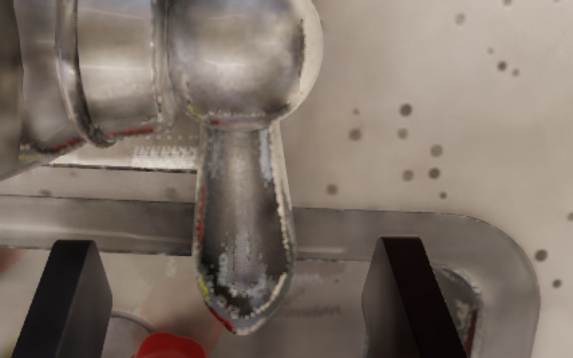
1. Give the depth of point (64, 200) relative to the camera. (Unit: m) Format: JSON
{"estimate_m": 0.123}
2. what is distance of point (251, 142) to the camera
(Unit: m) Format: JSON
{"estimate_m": 0.079}
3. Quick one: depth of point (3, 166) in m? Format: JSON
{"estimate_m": 0.068}
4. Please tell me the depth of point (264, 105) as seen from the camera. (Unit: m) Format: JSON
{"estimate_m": 0.069}
